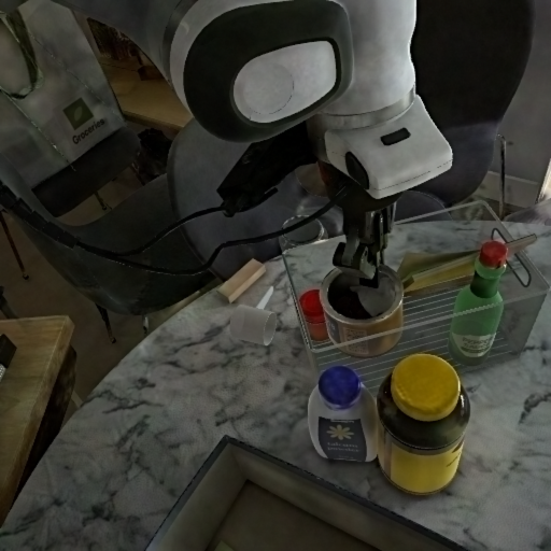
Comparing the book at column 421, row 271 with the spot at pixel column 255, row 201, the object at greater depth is the book at column 421, row 271.
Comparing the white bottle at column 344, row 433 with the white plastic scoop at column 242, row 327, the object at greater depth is the white plastic scoop.
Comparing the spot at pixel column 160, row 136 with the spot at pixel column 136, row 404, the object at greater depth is the spot at pixel column 160, row 136.
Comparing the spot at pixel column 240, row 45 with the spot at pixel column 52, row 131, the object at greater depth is the spot at pixel column 52, row 131.
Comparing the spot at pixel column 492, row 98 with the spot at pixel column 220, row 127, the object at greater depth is the spot at pixel column 492, row 98.
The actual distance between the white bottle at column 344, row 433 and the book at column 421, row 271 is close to 7.0 in.
